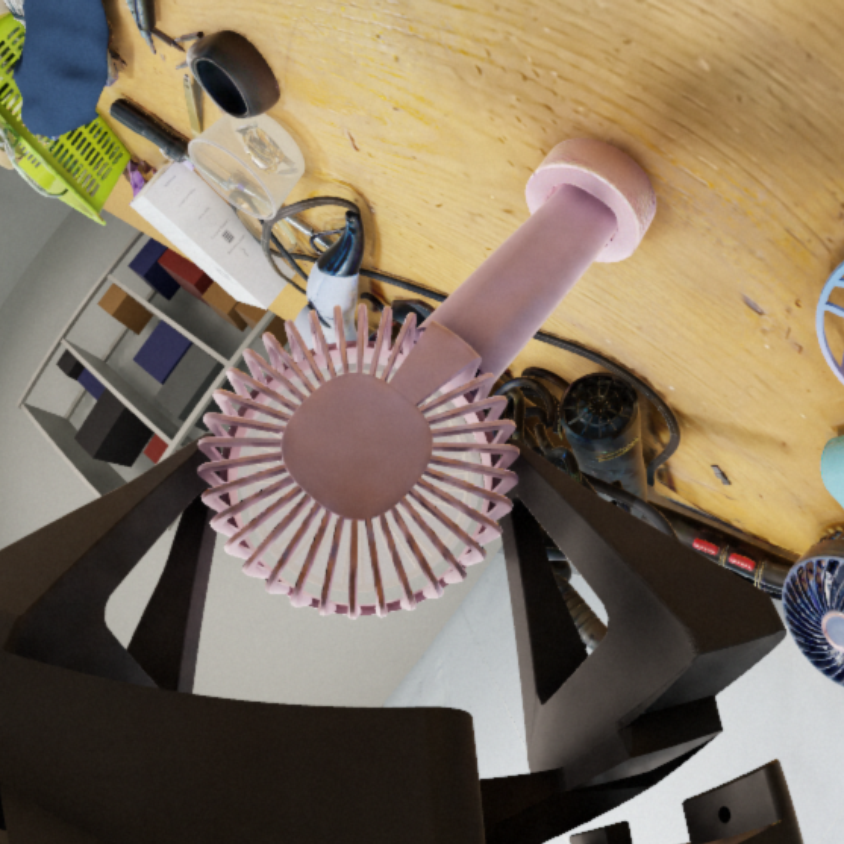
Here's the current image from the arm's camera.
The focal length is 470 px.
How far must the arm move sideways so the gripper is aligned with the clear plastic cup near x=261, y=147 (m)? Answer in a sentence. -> The sideways correction needed to align the end effector with the clear plastic cup near x=261, y=147 is 0.055 m to the left.
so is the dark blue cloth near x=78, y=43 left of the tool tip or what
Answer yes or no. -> Yes
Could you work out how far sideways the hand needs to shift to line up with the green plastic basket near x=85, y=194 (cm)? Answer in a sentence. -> Laterally, the green plastic basket near x=85, y=194 lies away from the gripper tips by 27.9 cm to the left.
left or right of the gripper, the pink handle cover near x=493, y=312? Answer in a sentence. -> With the gripper as reference, the pink handle cover near x=493, y=312 sits to the right.
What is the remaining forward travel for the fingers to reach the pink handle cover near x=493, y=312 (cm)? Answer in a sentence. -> Along the tool axis, the pink handle cover near x=493, y=312 sits beyond the tool tip by 1.6 cm.
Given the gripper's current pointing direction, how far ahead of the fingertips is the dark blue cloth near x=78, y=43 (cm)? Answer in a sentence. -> Looking down the gripper's axis, the fingertips are behind the dark blue cloth near x=78, y=43 by 18.7 cm.
